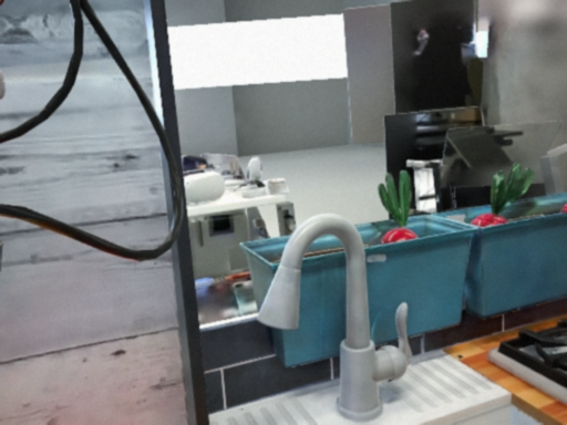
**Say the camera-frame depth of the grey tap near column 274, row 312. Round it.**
The depth is 46 cm.

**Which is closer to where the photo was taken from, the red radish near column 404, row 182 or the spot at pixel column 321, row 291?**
The spot at pixel column 321, row 291 is in front.

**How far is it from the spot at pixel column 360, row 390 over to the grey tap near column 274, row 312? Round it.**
Approximately 14 cm.

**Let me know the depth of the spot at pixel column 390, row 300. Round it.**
Approximately 58 cm.

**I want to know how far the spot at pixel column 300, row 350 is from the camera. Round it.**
The spot at pixel column 300, row 350 sits about 55 cm away.

